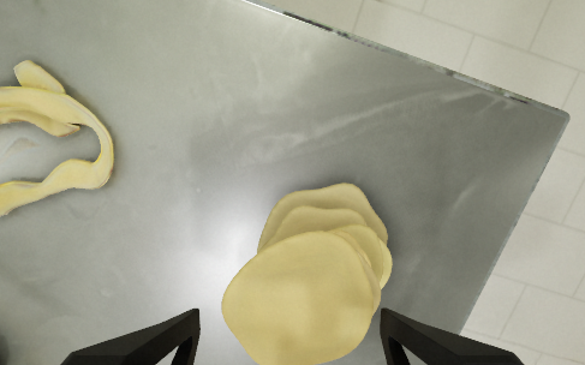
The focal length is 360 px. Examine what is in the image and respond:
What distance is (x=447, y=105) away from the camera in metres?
0.199

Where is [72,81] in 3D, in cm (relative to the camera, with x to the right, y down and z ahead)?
(-11.9, -5.5, 19.4)

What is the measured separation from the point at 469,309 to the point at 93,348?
209mm

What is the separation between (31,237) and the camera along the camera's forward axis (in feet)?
0.701

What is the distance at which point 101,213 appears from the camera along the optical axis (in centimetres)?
21.1

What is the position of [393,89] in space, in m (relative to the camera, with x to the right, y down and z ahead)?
(0.055, -0.051, 0.197)

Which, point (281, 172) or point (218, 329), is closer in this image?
point (281, 172)

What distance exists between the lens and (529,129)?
20.3 centimetres

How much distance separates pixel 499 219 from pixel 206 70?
188mm

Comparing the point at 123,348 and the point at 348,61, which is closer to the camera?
the point at 123,348

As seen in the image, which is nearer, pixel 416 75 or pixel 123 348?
pixel 123 348

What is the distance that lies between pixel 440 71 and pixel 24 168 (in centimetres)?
23.8

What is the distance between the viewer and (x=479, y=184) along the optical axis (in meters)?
0.209

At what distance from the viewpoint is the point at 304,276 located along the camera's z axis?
0.183 m

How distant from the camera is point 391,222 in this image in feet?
0.702

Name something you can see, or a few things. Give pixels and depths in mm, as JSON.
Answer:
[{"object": "yellow dough disc", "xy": [308, 287], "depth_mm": 184}, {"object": "curved yellow dough strip", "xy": [3, 103], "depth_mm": 185}]

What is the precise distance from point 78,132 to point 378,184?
0.172 m

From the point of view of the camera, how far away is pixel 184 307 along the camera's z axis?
225mm
